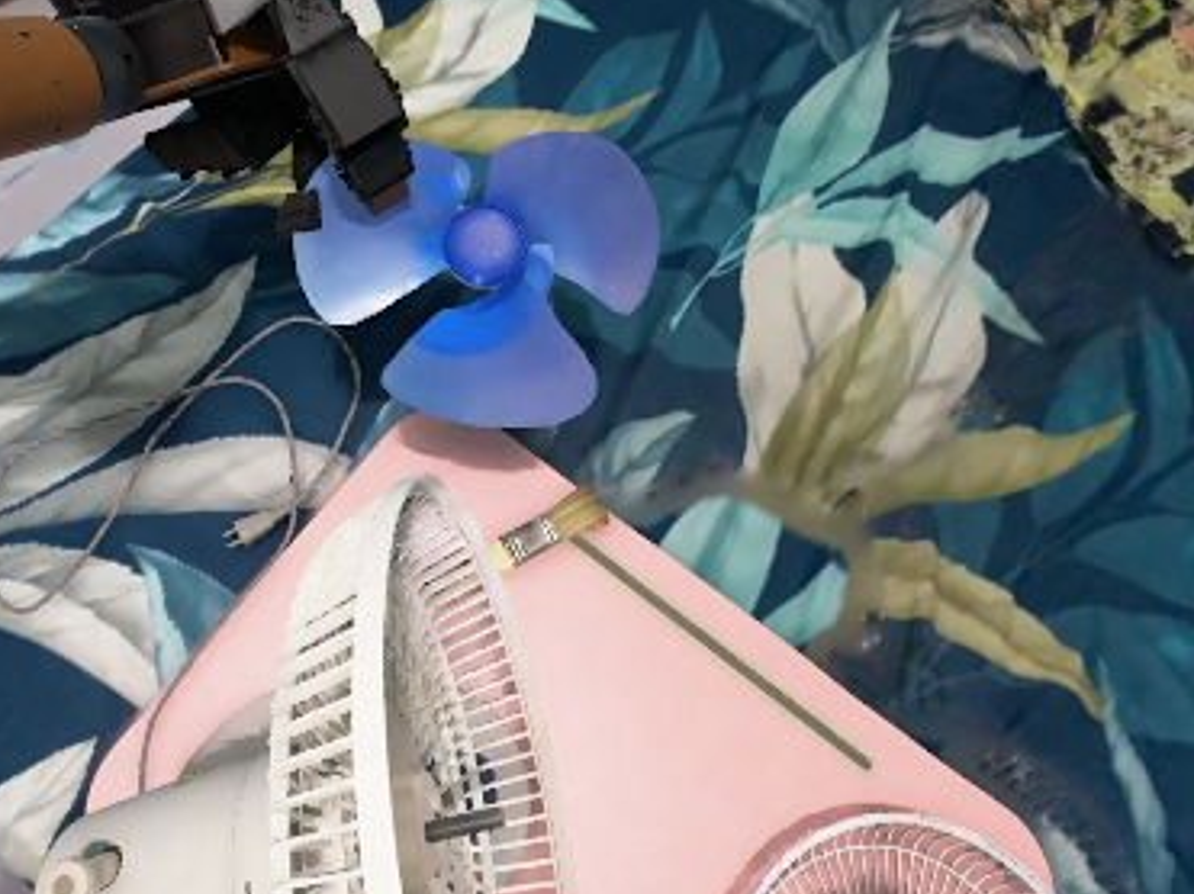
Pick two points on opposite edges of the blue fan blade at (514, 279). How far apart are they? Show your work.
Physical size ≈ 20.7 cm
Edges: (300, 279), (649, 279)
Size in the image = 649 - 300 = 349 px
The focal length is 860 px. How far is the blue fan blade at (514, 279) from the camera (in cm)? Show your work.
Distance = focal length · physical size / size in the image = 860 · 20.7 / 349 = 51.0 cm
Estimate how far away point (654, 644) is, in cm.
64.4
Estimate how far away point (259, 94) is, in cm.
51.8
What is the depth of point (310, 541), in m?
0.64
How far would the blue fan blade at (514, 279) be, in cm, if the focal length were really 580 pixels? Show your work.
Distance = focal length · physical size / size in the image = 580 · 20.7 / 349 = 34.4 cm
